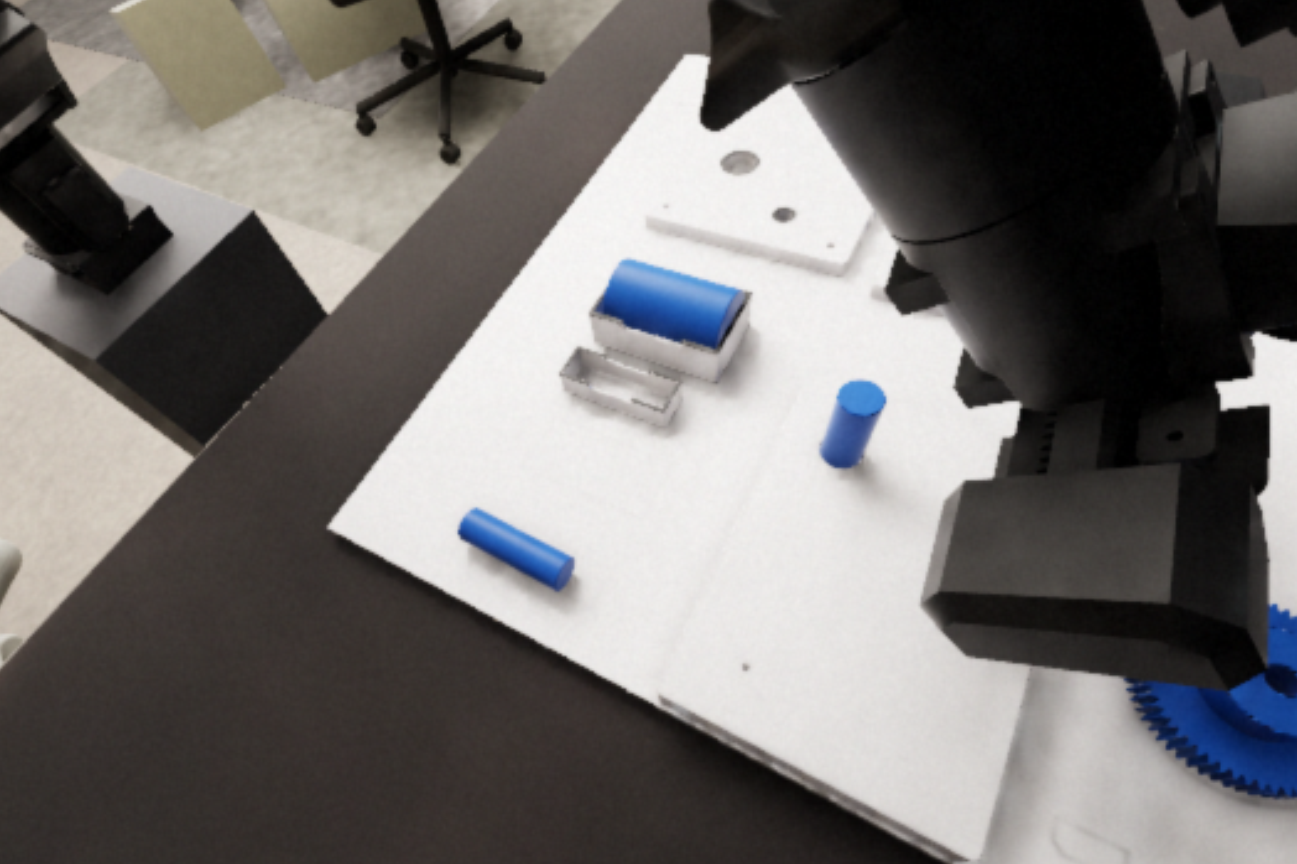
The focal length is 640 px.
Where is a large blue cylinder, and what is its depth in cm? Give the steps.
Position in the image: (667, 298)
Opposite edges: (607, 286), (730, 322)
Size in the image = √((730 − 607)² + (322 − 286)²) = 128 px
Actual size ≈ 5.9 cm
Depth = focal length × actual size ÷ size in the image = 640 × 5.9 ÷ 128 = 29.5 cm
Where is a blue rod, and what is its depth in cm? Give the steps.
Position in the image: (553, 575)
Opposite edges: (460, 520), (569, 576)
Size in the image = √((569 − 460)² + (576 − 520)²) = 123 px
Actual size ≈ 5.1 cm
Depth = focal length × actual size ÷ size in the image = 640 × 5.1 ÷ 123 = 26.5 cm
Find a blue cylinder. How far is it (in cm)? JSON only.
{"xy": [867, 402], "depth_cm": 22.3}
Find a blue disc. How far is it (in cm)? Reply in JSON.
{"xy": [1280, 738], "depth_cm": 18.7}
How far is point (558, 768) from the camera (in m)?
0.23
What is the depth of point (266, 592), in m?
0.29
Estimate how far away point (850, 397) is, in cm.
22.5
